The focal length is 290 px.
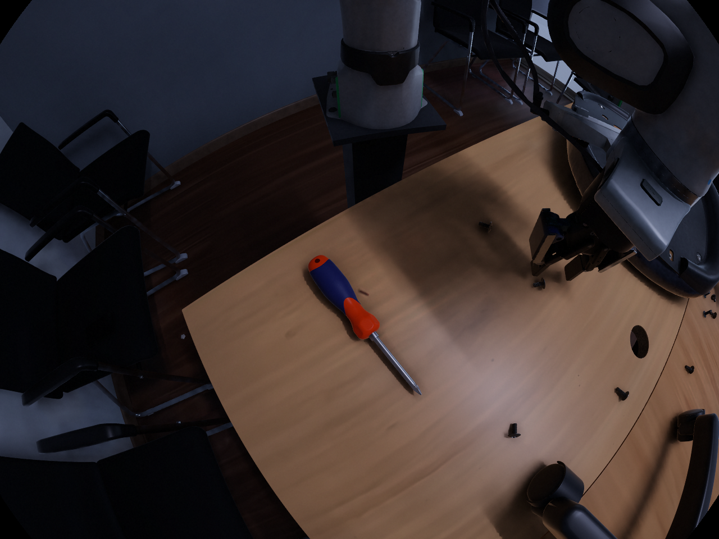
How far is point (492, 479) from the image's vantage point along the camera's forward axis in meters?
0.238

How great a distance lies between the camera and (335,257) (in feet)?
1.161

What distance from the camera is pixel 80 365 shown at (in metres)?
0.415

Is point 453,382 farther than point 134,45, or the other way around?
point 134,45

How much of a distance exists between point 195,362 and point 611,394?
1269 mm

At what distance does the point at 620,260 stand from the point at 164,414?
1.432 metres

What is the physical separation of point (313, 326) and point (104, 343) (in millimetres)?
743

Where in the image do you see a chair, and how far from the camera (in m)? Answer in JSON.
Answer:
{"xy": [55, 192], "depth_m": 0.738}

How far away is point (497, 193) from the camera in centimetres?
39.3

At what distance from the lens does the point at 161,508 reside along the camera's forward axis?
0.420 meters

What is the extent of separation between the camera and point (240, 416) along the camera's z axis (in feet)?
0.905

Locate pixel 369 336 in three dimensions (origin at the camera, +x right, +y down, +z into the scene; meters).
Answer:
(0.011, 0.069, 0.297)

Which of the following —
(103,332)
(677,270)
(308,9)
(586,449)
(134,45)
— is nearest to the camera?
(586,449)

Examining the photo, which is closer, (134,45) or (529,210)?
(529,210)

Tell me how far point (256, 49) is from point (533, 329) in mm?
1655

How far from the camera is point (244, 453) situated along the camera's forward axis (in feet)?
2.859

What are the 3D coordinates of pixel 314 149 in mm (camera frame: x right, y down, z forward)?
(-244, -650, 1474)

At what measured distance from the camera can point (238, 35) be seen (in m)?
1.027
